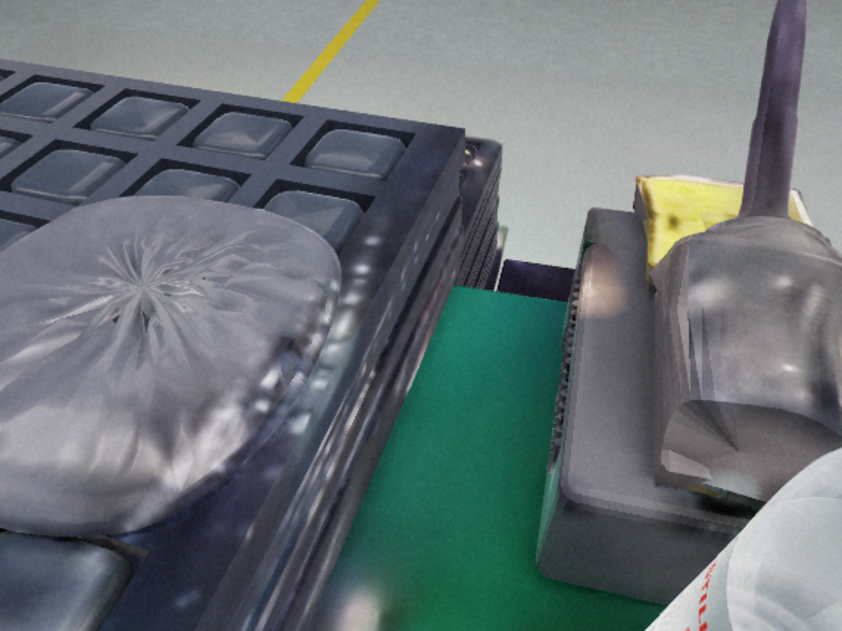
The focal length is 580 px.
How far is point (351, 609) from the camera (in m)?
0.267
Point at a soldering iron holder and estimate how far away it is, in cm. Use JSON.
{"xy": [738, 406], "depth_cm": 17.6}
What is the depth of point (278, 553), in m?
0.214
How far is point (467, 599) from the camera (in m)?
0.270
